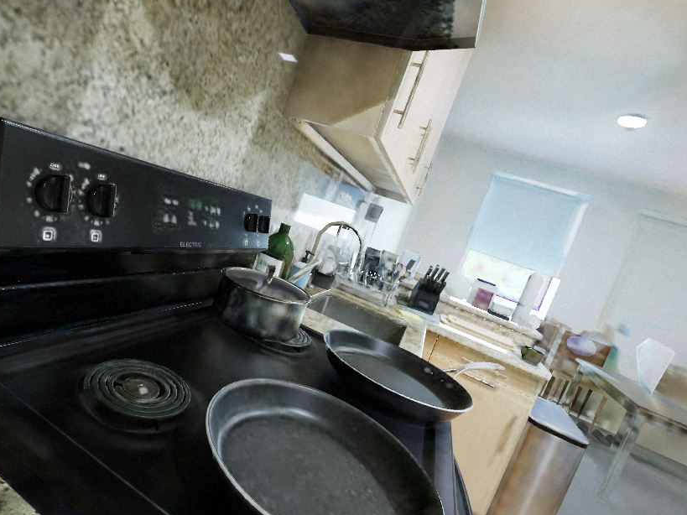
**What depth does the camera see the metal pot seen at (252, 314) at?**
0.806 m

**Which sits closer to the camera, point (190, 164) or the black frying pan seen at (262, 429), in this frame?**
the black frying pan seen at (262, 429)

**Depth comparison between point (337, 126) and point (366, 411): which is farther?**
point (337, 126)

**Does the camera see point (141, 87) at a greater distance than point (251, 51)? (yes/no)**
no

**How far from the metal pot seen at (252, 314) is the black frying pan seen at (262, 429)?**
0.318 m

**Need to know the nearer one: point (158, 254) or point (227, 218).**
point (158, 254)

